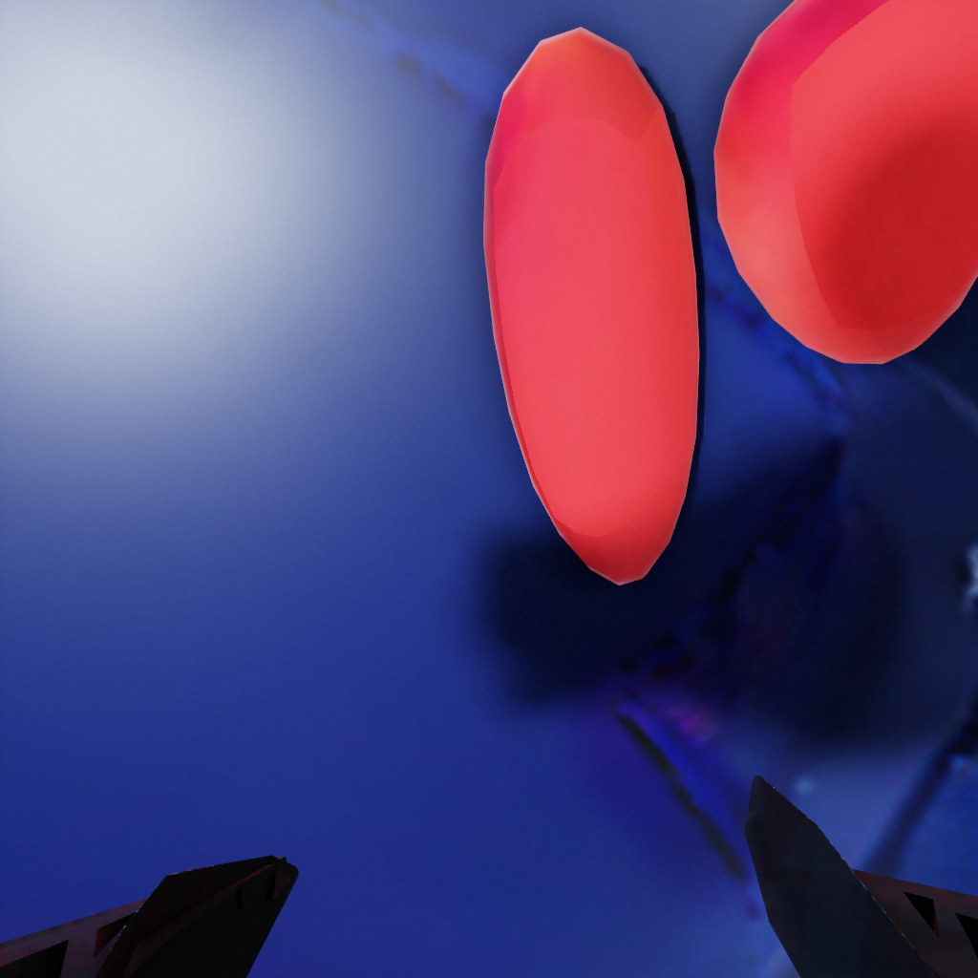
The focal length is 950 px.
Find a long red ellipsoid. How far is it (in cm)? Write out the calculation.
Position in the image: (609, 423)
Edges: (564, 32), (625, 583)
Apparent size = √((625 - 564)² + (583 - 32)²) = 554 px
Real size ≈ 10.7 cm
Depth = focal length × real size / apparent size = 950 × 10.7 / 554 = 18.3 cm
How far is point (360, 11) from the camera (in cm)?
18.4
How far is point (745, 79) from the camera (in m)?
0.172
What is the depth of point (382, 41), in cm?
18.5
